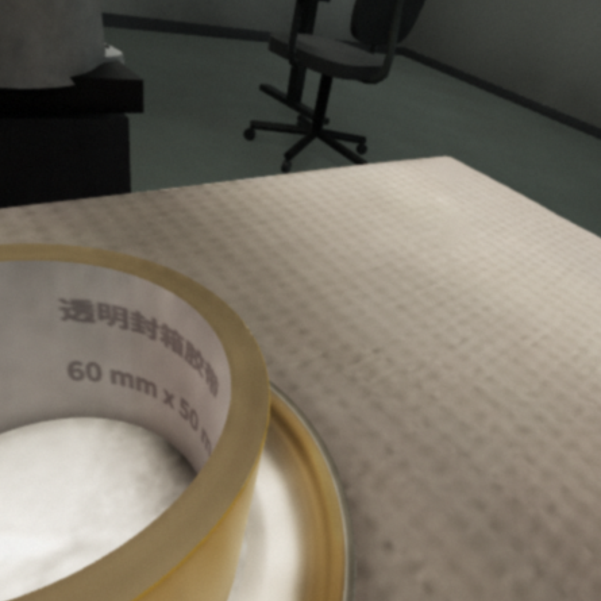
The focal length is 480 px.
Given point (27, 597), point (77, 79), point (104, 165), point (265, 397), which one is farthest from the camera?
point (104, 165)

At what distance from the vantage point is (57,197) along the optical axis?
0.373m

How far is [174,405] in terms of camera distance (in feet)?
0.456

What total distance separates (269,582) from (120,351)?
72 millimetres

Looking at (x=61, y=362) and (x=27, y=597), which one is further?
(x=61, y=362)

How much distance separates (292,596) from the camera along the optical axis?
119 mm

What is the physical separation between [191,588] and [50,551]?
0.063 metres

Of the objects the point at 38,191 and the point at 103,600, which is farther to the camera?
the point at 38,191

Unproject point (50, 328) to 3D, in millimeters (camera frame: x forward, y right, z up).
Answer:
(130, -64, -7)

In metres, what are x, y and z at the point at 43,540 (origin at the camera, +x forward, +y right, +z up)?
(0.124, -0.062, -0.059)

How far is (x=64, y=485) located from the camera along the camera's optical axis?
0.446 ft

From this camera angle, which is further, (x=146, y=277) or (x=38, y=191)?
(x=38, y=191)

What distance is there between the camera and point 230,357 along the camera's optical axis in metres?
0.103

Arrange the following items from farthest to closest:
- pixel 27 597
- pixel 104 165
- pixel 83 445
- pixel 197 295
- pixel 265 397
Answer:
pixel 104 165, pixel 83 445, pixel 197 295, pixel 265 397, pixel 27 597

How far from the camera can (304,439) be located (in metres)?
0.150

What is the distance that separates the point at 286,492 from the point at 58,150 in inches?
12.28

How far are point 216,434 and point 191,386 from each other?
1.6cm

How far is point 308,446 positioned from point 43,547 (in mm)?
71

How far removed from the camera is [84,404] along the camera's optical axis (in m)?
0.149

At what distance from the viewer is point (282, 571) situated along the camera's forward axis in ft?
0.408

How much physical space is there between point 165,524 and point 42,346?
7.9 cm

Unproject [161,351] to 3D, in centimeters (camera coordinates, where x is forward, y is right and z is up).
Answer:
(13.0, -3.6, -1.4)

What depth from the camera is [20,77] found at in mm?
317
